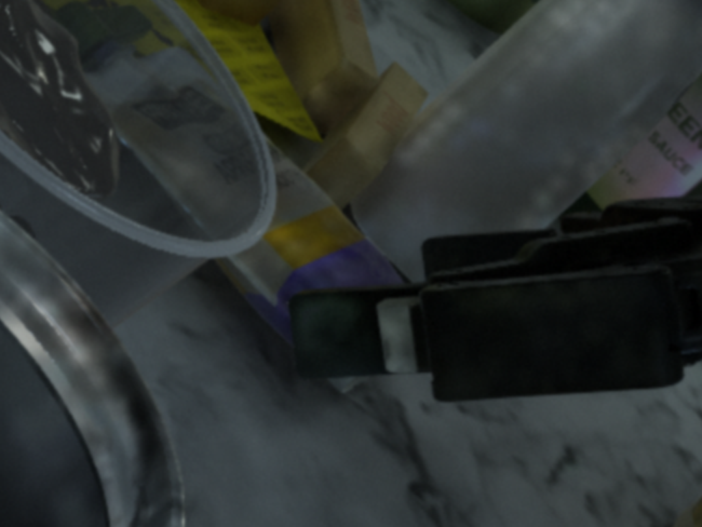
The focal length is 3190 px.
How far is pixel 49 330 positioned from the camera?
1.687 ft

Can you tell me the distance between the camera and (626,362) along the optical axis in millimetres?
743

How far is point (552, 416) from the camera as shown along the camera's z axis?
94.2 centimetres

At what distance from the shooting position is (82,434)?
0.509 meters

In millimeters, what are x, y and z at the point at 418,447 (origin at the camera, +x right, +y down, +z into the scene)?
(18, 50, 864)

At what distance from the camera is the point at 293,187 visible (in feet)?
2.774

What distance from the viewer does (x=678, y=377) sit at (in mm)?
744

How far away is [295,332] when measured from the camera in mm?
798

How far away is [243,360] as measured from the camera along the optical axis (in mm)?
826

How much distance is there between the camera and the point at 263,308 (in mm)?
835
